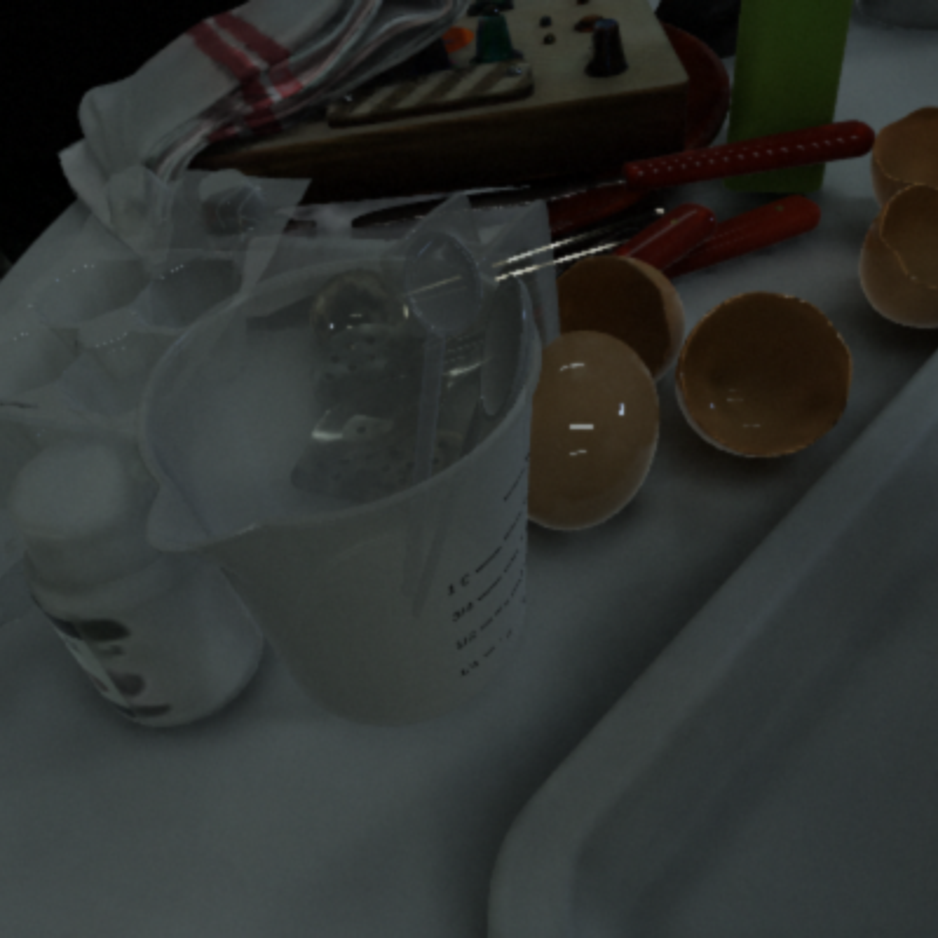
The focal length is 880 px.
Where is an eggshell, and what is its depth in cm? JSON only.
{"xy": [772, 388], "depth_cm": 26.8}
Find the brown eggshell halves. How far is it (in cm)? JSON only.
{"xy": [925, 242], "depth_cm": 28.8}
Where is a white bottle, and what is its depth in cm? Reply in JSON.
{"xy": [146, 664], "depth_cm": 20.6}
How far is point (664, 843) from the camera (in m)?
0.177
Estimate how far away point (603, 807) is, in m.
0.164
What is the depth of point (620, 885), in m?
0.169
